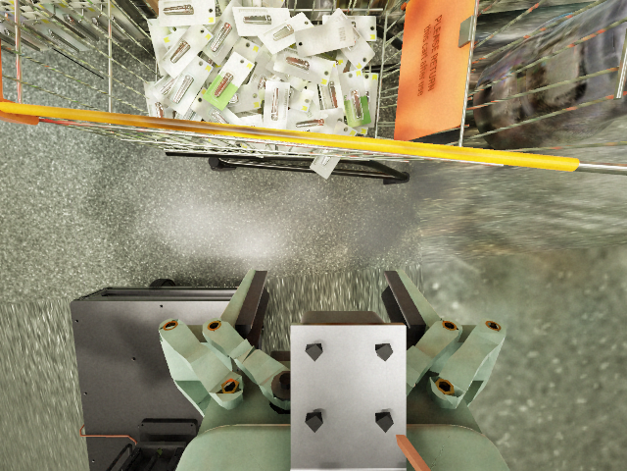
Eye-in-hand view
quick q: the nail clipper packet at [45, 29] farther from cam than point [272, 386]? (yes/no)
yes
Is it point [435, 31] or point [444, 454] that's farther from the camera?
point [435, 31]
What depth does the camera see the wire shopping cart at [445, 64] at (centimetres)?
41.2 centimeters
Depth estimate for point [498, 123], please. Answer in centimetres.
92.4 centimeters
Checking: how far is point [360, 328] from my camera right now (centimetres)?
6.0 centimeters
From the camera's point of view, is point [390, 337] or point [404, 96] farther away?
point [404, 96]
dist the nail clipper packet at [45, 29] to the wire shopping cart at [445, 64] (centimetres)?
91.2 centimeters
